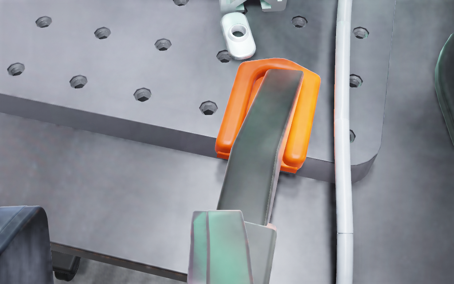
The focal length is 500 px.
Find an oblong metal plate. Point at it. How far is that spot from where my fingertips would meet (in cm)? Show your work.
Where the fingertips would meet: pixel (122, 266), depth ≈ 7.4 cm
Oblong metal plate: pixel (236, 49), depth ≈ 19.7 cm
Forward = object depth − fingertip depth = 19.7 − 7.4 = 12.3 cm
Right of the fingertips ≈ 1.9 cm
Down from the fingertips ≈ -5.4 cm
Distance = √(forward² + right² + down²) = √(12.3² + 1.9² + (-5.4)²) = 13.6 cm
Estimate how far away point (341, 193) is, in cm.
15.8
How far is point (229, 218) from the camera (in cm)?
6.6
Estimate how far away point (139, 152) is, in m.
0.190
